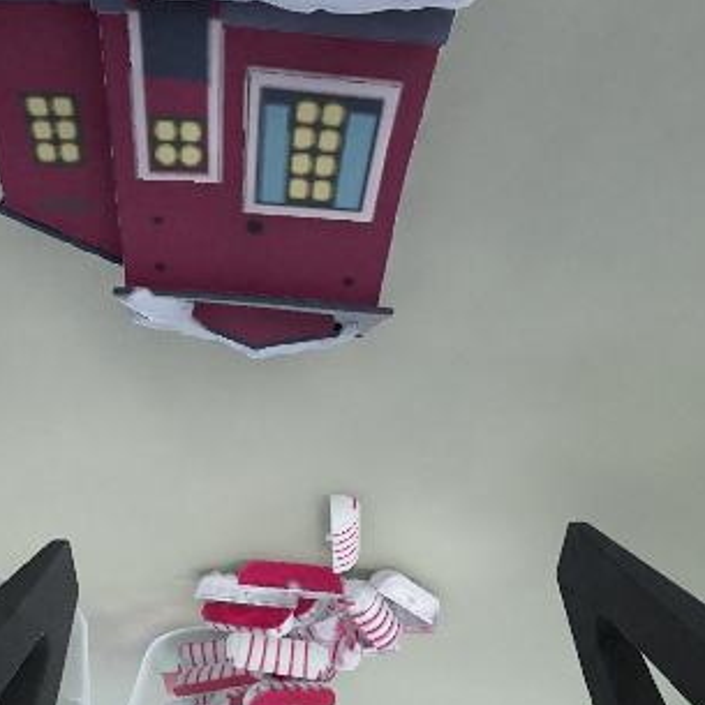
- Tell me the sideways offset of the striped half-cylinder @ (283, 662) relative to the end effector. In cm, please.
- left: 0.7 cm
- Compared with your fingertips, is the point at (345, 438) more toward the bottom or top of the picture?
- top
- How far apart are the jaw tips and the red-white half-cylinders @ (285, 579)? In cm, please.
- 22.4 cm
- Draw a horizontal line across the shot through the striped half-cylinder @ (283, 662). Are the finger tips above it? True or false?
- true
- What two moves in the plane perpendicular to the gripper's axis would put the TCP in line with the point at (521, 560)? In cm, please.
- right: 11.3 cm, then down: 17.0 cm
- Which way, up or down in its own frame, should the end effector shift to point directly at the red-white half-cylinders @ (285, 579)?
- down
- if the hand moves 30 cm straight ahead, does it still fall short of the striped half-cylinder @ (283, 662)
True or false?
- false
